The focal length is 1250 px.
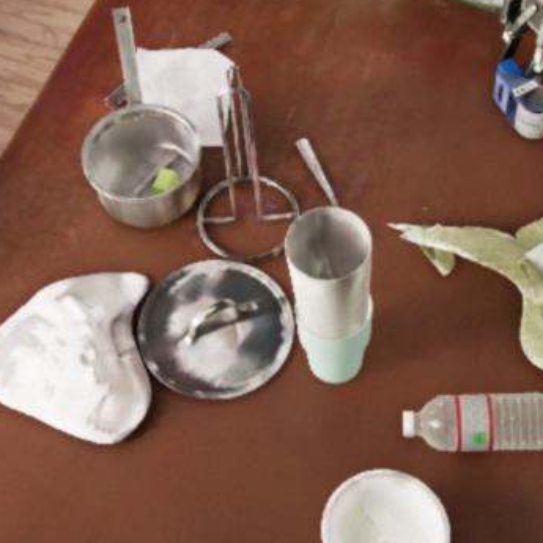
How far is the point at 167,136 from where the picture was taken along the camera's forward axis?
66.12 inches

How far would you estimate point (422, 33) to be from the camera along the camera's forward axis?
69.86 inches

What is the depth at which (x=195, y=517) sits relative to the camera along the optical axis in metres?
1.442

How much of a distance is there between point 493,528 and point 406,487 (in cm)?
11.5

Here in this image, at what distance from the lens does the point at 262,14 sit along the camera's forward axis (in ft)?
5.935

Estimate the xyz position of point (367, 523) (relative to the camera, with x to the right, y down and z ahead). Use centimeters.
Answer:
(10.6, 27.9, 139.7)

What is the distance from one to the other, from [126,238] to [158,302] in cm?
11.0

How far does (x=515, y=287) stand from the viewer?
5.136ft

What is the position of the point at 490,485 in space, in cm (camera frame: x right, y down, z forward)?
(25.0, 24.4, 144.1)

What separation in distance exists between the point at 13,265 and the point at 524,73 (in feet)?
2.386

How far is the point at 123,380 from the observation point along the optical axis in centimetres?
150.3

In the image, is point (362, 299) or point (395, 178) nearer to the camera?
point (362, 299)

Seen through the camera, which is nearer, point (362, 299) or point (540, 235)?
point (362, 299)

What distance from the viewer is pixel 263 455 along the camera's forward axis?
58.03 inches

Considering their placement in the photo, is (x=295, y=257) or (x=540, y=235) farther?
(x=540, y=235)

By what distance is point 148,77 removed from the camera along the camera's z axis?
1.742m

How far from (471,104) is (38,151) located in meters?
0.598
